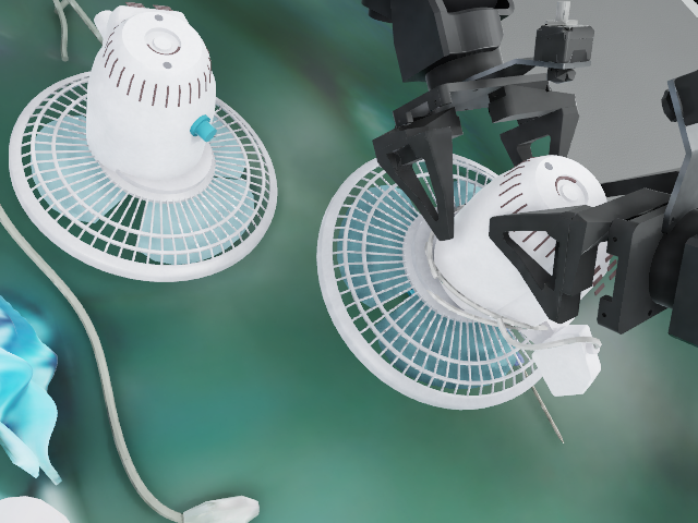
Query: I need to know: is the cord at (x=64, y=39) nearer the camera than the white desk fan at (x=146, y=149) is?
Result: No
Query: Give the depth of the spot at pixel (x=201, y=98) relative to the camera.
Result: Approximately 45.6cm
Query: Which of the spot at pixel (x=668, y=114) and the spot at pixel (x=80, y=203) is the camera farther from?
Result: The spot at pixel (x=80, y=203)
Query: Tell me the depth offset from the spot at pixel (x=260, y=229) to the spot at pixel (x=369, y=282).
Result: Approximately -8.9cm
